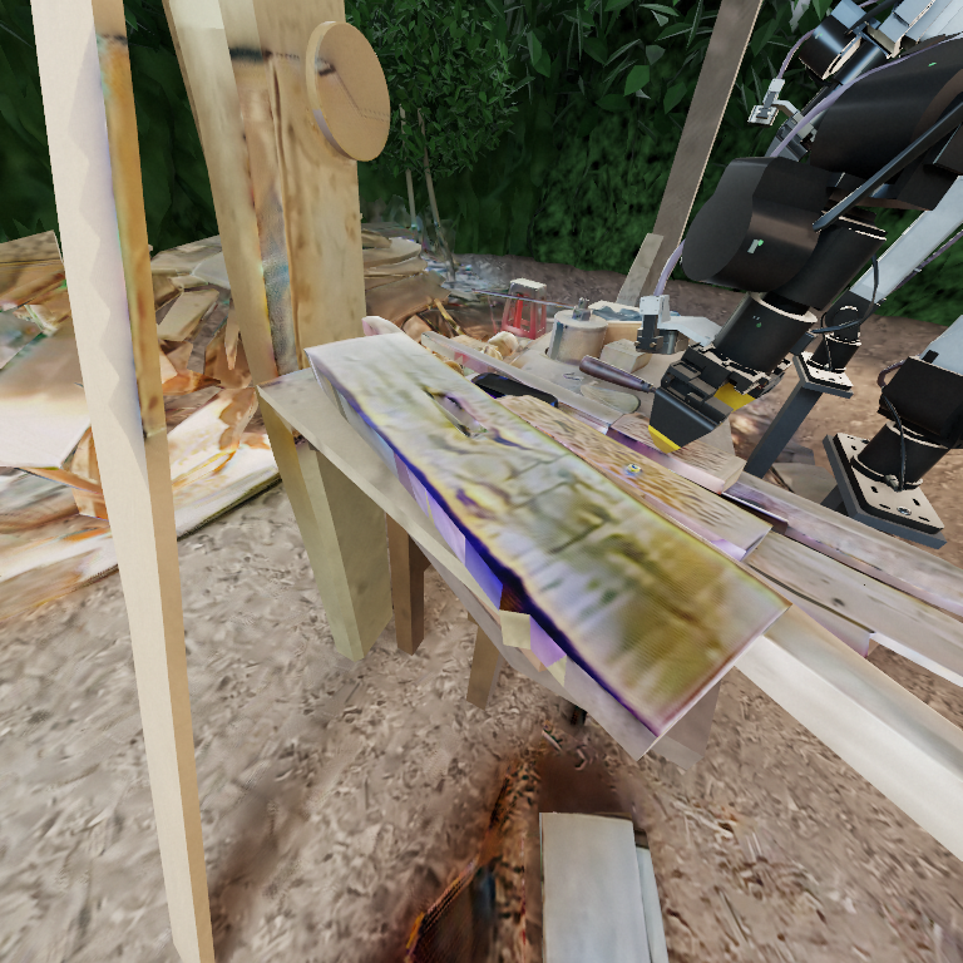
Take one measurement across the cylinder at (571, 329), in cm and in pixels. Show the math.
Actual size ~ 9.7 cm
Endpoints: (553, 325), (604, 338)
Size in the image = sqrt((604 - 553)**2 + (338 - 325)**2) = 53 px
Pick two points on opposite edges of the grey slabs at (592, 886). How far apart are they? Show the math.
Actual size ~ 18.0 cm
Endpoints: (541, 888), (641, 886)
Size in the image = sqrt((641 - 541)**2 + (888 - 886)**2) = 100 px
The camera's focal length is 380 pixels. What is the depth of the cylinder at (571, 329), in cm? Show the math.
Distance = focal length * actual size / size in the image = 380 * 9.7 / 53 = 69.5 cm
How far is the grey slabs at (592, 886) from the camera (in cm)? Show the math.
Distance = focal length * actual size / size in the image = 380 * 18.0 / 100 = 68.4 cm
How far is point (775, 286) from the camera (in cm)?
27.4
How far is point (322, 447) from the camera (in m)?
0.36
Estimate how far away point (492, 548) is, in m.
0.21
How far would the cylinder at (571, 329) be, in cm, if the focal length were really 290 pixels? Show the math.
Distance = focal length * actual size / size in the image = 290 * 9.7 / 53 = 53.1 cm
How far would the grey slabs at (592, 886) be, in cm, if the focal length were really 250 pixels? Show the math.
Distance = focal length * actual size / size in the image = 250 * 18.0 / 100 = 45.0 cm
